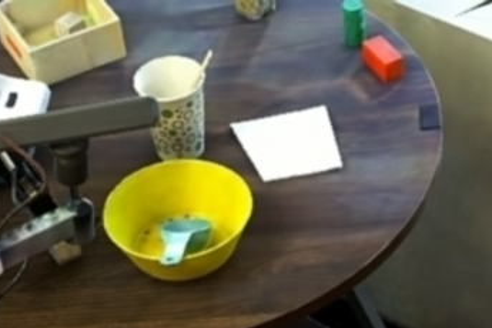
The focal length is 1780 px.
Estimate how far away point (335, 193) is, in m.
2.198
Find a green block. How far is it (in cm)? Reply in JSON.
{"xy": [357, 27], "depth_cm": 238.7}
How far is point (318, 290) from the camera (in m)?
2.076
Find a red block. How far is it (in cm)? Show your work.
Pixel: (385, 64)
Edges: (365, 41), (401, 76)
Span in pixels = sqrt((401 - 365)^2 + (76 - 41)^2) = 50 px
Real span ≈ 6.8 cm
Depth = focal length * real span / span in pixels = 1780 * 6.8 / 50 = 242.1 cm
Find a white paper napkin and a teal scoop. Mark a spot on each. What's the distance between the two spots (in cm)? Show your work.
White paper napkin: at (277, 139), depth ≈ 227.4 cm
Teal scoop: at (193, 228), depth ≈ 213.8 cm
Difference across the image ≈ 15.2 cm
Depth difference = 227.4 - 213.8 = 13.6 cm
Distance = sqrt(difference across the image^2 + depth difference^2) = sqrt(15.2^2 + 13.6^2) = 20.4 cm
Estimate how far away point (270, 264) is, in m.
2.112
